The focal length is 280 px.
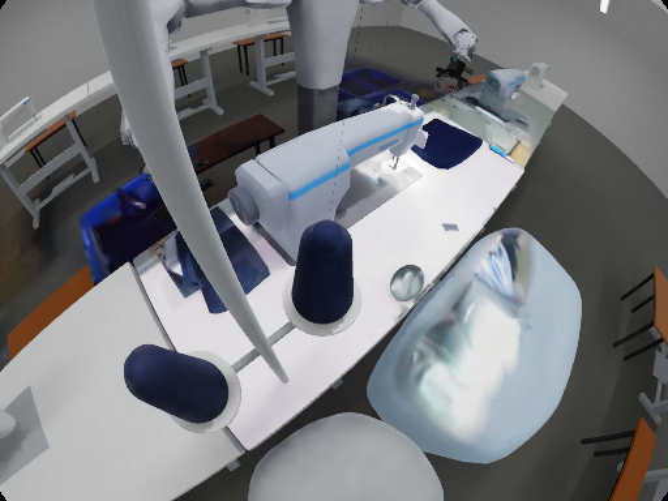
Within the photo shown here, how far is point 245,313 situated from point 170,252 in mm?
555

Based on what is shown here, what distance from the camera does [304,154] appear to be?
50.9 cm

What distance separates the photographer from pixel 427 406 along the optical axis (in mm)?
550

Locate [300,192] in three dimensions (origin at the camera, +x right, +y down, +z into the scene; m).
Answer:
(-0.058, -0.102, 0.488)

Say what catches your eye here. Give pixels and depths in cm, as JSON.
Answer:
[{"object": "pale blue rounded slab", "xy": [482, 326], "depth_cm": 64.4}, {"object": "navy fabric panel", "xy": [448, 136], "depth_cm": 98.6}, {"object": "sewing machine", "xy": [356, 185], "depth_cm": 79.5}, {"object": "thread stand", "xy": [153, 110], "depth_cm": 6.4}]

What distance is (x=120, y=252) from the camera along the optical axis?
886mm

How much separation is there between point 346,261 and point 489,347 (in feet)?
2.005

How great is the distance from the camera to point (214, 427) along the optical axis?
22.3 cm

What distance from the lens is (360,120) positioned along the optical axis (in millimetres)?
596

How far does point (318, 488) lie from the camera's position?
1.439 feet

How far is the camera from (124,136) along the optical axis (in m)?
0.382

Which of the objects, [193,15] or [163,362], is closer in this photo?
[163,362]

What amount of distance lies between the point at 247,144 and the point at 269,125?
0.208m

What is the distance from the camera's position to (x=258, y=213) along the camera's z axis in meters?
0.487

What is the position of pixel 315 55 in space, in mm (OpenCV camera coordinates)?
(-57, -593, 721)

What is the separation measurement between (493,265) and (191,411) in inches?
32.79

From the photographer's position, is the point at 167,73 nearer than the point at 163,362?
No

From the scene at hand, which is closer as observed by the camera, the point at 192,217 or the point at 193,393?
the point at 192,217
